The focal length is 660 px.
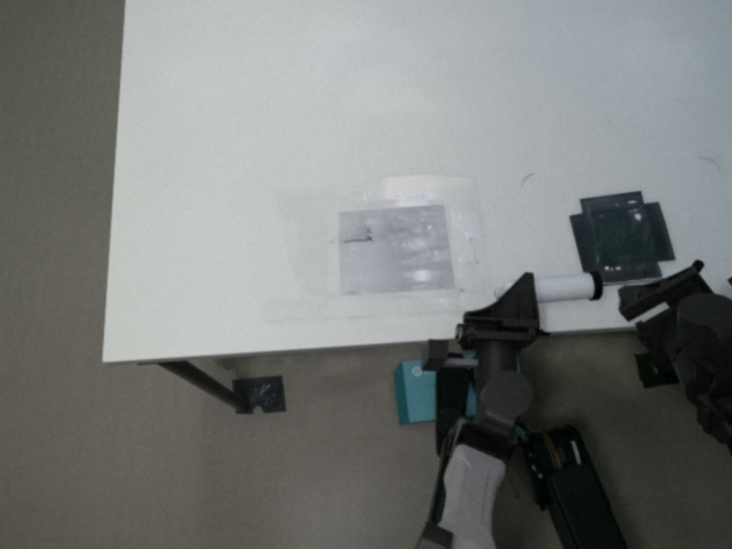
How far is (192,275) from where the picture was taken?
1.081m

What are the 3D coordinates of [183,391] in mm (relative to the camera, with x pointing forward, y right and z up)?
(1769, -486, -312)

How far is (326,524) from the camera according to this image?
1.654m

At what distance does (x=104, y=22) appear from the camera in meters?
2.157

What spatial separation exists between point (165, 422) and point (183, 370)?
624 mm

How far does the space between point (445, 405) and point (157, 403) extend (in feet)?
2.491

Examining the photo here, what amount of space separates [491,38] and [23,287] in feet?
4.744

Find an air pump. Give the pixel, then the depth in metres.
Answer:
(559,286), 0.925 metres

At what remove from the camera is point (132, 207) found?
3.682 ft

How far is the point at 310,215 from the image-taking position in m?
1.106

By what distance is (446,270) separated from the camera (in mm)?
1068

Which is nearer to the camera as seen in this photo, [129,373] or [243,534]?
[243,534]

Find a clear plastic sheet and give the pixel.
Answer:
(339, 241)

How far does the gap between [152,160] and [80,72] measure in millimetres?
1174

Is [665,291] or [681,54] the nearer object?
[665,291]

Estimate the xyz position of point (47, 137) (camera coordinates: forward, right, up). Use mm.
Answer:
(2028, -972, 417)

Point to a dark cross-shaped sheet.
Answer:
(636, 245)

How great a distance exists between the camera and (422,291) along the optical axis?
105.9cm

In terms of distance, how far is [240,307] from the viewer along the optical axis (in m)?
1.061
